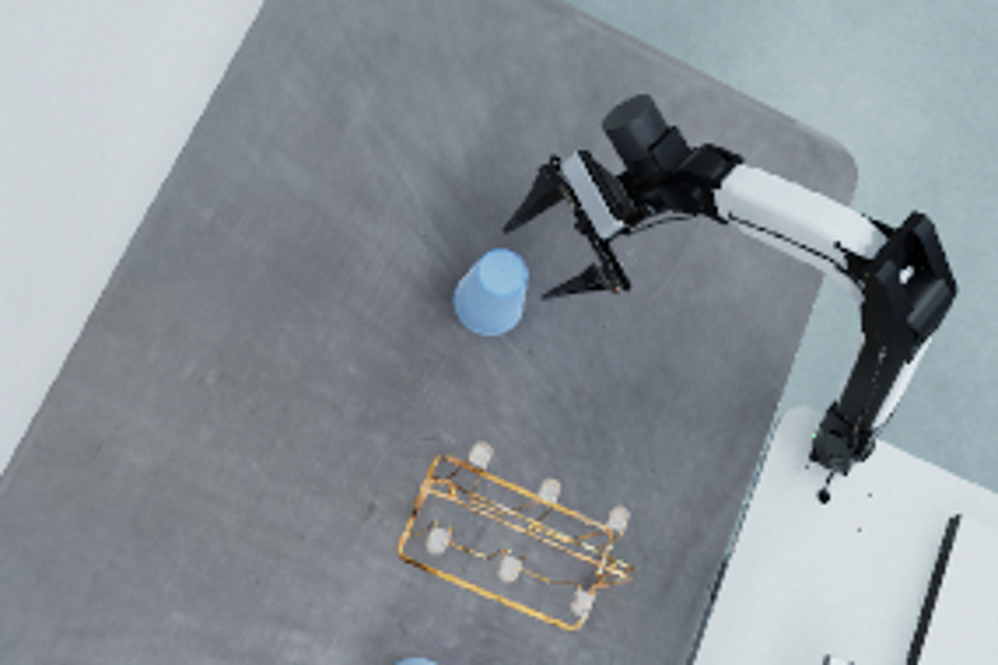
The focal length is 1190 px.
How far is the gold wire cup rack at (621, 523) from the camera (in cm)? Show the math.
Real span ≈ 23.6 cm
Opposite edges: (420, 491), (627, 580)
Apparent span = sqrt((627 - 420)^2 + (580 - 491)^2) = 225 px
Distance = focal length * real span / apparent span = 1190 * 23.6 / 225 = 124.8 cm
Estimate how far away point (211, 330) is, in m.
1.34
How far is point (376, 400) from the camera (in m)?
1.37
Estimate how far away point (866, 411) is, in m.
1.32
